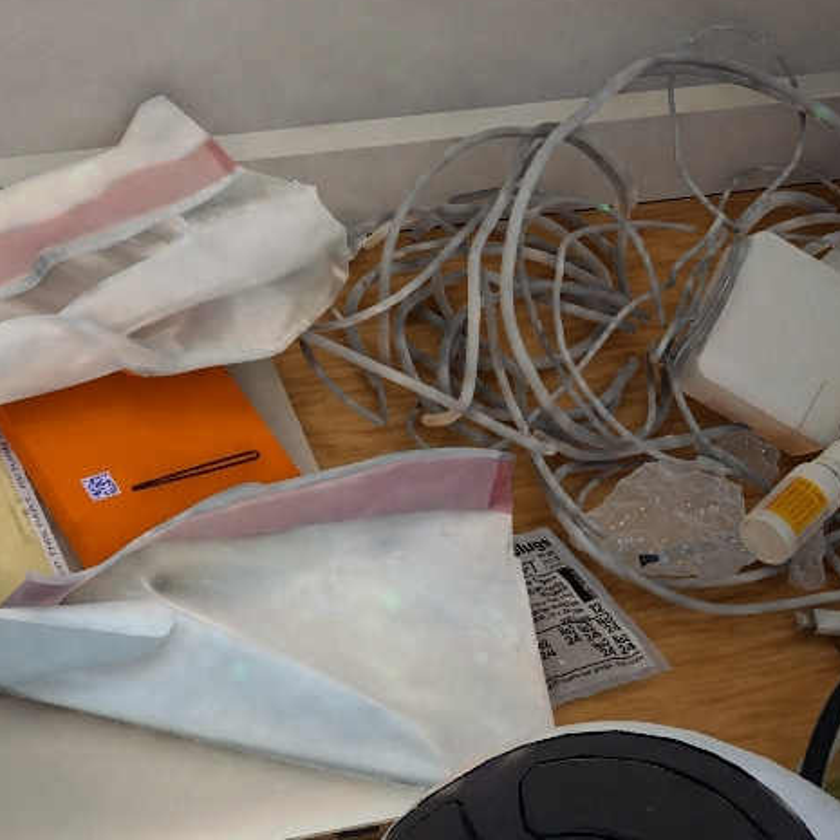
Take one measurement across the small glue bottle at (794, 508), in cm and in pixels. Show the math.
Actual size ≈ 2.3 cm
Edge pixels: (775, 489), (816, 530)
Size in pixels = √((816 - 775)² + (530 - 489)²) = 58 px
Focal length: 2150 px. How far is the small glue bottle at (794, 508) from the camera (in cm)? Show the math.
Depth = focal length · actual size / size in pixels = 2150 · 2.3 / 58 = 85.3 cm
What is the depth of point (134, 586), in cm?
77.5
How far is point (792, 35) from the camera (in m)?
1.004
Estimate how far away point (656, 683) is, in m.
0.835
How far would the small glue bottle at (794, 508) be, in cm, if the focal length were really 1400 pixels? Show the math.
Depth = focal length · actual size / size in pixels = 1400 · 2.3 / 58 = 55.5 cm
